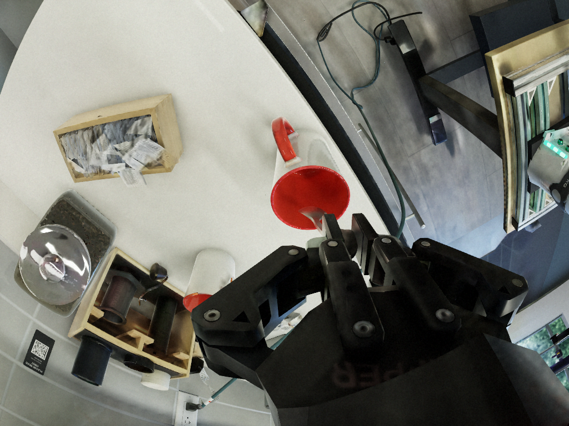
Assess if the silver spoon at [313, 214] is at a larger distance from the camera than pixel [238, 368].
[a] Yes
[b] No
a
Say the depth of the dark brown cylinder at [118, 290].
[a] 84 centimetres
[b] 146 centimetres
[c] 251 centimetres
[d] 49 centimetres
d
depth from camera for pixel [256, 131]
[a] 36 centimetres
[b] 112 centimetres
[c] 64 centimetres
a
